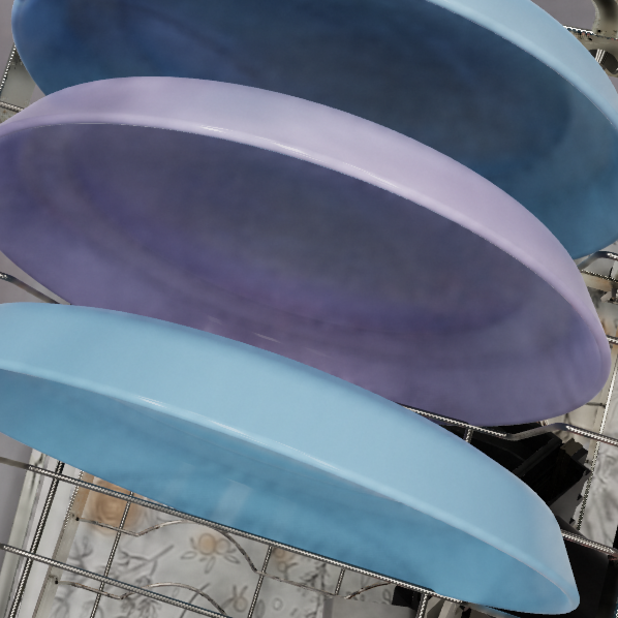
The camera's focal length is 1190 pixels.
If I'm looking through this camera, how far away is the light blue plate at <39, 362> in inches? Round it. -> ~11 inches
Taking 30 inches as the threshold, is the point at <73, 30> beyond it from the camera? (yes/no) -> no
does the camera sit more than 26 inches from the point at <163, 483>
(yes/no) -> no
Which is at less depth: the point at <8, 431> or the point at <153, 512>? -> the point at <8, 431>
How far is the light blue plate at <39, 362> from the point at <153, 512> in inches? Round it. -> ~20 inches
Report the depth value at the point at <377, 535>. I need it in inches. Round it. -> ~17 inches
